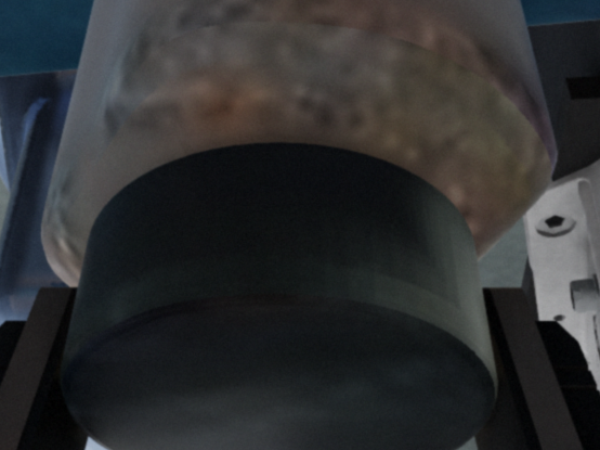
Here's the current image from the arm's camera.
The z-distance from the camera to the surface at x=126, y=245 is 11.9cm.
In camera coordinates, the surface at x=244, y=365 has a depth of 11.9cm.
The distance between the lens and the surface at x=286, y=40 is 11.7cm.
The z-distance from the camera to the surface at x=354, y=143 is 12.4cm.
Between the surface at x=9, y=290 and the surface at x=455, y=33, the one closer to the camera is the surface at x=455, y=33.
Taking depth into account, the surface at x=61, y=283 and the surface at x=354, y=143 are 34.1cm apart.
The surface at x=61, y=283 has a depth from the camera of 44.0cm.
